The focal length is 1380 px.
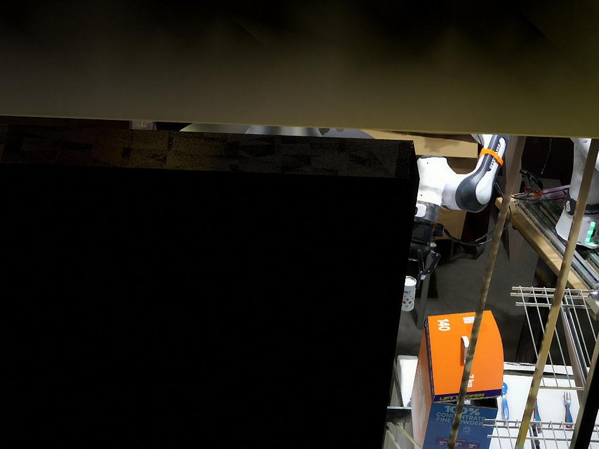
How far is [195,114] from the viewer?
2.195m

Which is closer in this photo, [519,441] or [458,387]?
[519,441]

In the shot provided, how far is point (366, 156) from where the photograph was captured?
224.9cm

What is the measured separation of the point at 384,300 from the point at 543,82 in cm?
44.2

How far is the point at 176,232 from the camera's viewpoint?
86.34 inches

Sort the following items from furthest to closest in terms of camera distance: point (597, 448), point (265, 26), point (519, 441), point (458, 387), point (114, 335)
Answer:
point (597, 448), point (458, 387), point (519, 441), point (114, 335), point (265, 26)

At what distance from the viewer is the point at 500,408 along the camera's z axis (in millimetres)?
3554

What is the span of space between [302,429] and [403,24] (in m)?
0.773

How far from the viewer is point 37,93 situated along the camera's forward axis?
7.098 ft

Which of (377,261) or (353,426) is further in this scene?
(353,426)

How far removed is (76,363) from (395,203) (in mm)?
623

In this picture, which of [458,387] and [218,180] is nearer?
[218,180]

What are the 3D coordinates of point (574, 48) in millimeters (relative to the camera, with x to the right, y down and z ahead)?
(427, -274, 2144)

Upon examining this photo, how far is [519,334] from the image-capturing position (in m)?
5.215

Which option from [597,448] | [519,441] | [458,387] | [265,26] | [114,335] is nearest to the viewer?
[265,26]

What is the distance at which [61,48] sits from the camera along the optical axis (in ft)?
6.947

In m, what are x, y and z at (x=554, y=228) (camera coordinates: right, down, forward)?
(0.796, 0.012, 4.311)

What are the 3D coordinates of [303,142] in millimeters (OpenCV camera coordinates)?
(6, -133, 2230)

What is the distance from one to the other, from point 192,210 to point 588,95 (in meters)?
0.656

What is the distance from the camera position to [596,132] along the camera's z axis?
7.342 feet

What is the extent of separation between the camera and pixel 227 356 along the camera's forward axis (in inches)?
92.59

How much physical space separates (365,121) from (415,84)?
0.102 m

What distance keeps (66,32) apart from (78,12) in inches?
1.54
